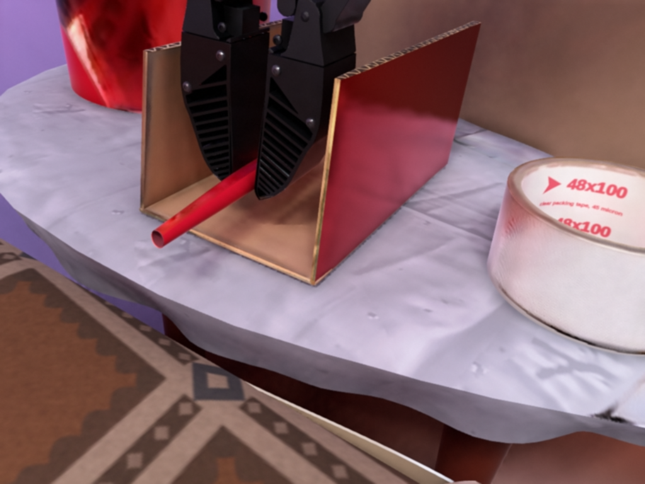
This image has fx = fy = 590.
- 3D distance between the long red tube located at (232, 186) and pixel (220, 439): 10 cm
- farther object (pixel (460, 193) | the long red tube located at (232, 186)): pixel (460, 193)
- distance camera to pixel (227, 404): 18 cm
- sensor-to-pixel (220, 439) distance: 17 cm
- pixel (600, 366) range from camera: 21 cm
- pixel (74, 328) depth value: 21 cm
- line length pixel (589, 220) to pixel (439, 386): 13 cm
